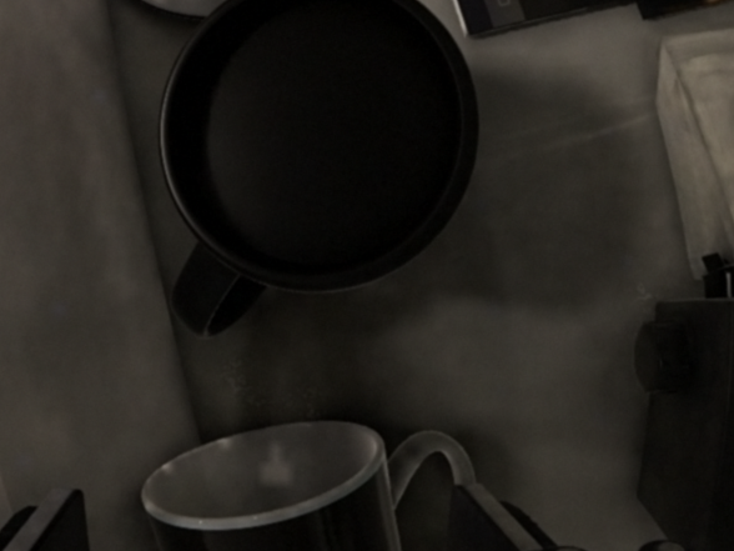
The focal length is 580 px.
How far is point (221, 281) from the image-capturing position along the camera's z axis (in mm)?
168

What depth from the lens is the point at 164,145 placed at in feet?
0.484

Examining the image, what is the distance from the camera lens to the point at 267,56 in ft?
0.496

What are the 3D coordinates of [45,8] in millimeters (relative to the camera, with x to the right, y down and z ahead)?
(-125, -105, 186)

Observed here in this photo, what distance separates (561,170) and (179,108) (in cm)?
15.0

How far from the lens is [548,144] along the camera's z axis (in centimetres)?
22.3

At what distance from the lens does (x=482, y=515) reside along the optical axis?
0.115 m

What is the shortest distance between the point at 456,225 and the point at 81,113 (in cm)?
15.7

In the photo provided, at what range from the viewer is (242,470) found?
9.40 inches

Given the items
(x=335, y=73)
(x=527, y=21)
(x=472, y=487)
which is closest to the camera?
(x=472, y=487)

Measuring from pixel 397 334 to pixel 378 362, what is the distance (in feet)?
0.047

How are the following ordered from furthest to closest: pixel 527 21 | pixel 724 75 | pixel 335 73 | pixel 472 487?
pixel 527 21
pixel 724 75
pixel 335 73
pixel 472 487

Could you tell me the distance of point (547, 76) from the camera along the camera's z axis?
220 mm

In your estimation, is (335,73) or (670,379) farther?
(670,379)

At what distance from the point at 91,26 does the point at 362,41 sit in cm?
15.1

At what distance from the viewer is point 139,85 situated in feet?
0.789

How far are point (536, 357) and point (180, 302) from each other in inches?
5.56

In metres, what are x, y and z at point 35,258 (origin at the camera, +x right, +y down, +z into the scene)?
(-0.105, -0.004, 0.163)

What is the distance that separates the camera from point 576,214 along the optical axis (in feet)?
0.735

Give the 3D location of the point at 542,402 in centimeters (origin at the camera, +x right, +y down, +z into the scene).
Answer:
(7.4, 5.3, 23.2)

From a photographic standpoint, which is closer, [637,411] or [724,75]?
[724,75]

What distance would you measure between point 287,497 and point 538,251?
0.486 ft
